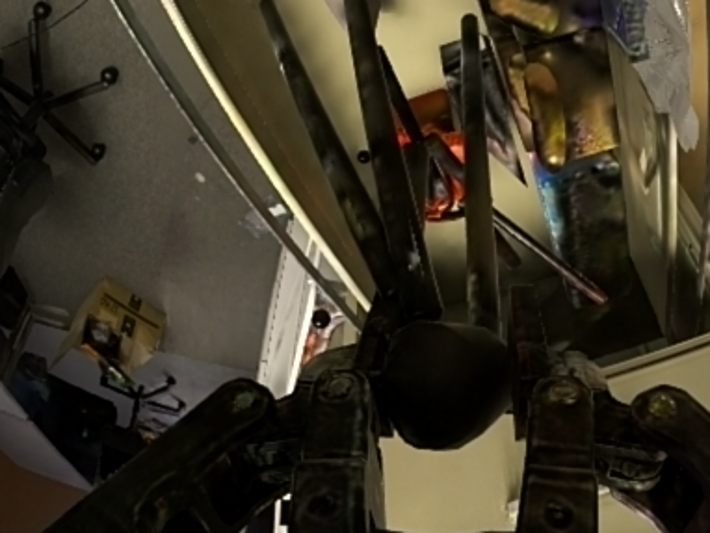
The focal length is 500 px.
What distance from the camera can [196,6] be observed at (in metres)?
0.313

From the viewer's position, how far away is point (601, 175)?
1.405ft

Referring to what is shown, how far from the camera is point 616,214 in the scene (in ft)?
1.521

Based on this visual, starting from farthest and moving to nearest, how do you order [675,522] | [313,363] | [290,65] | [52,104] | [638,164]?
1. [52,104]
2. [638,164]
3. [290,65]
4. [313,363]
5. [675,522]

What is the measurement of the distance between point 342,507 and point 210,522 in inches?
1.48

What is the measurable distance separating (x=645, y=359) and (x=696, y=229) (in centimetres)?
14.9

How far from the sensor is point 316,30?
452 mm

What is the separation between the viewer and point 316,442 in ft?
0.282

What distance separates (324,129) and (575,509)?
0.139 m

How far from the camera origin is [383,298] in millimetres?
126

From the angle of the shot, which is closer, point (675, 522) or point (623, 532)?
point (675, 522)

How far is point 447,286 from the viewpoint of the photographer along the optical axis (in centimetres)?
73.2

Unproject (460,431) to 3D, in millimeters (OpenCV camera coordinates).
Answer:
(22, 37, 105)

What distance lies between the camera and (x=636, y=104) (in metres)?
0.394

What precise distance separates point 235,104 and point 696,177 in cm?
78.5

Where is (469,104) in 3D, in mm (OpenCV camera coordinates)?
(47, -68, 195)

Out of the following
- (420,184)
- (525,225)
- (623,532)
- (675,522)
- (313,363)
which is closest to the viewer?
(675,522)

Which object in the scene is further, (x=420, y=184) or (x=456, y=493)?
(x=456, y=493)

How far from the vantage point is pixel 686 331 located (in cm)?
54.9

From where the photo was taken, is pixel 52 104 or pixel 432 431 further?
pixel 52 104

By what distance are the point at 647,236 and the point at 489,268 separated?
472mm

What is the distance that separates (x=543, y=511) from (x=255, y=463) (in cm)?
6.0

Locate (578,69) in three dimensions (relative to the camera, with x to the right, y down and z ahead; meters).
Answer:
(0.175, -0.157, 0.343)
